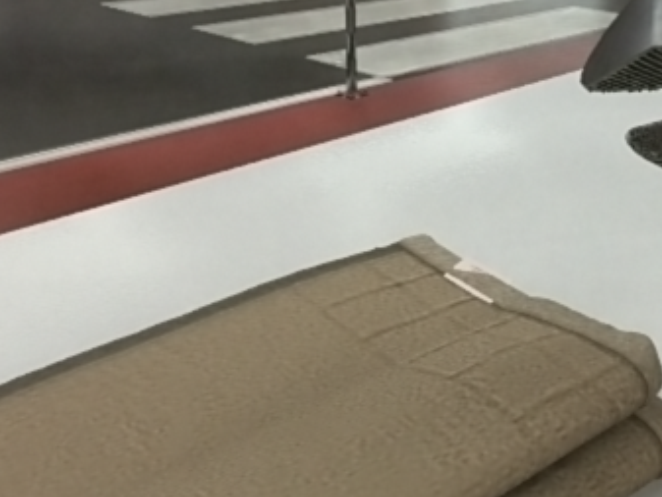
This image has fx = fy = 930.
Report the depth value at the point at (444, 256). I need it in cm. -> It's roughly 42.4 centimeters from the lens.
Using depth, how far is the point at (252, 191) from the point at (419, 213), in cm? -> Close to 11.0 centimeters.
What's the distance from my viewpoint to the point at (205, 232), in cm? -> 54.6 centimeters, roughly.
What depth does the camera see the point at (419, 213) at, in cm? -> It's roughly 56.5 centimeters from the lens.
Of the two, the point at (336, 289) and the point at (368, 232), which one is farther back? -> Probably the point at (368, 232).
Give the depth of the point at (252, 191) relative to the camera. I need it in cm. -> Depth: 60.3 centimeters.
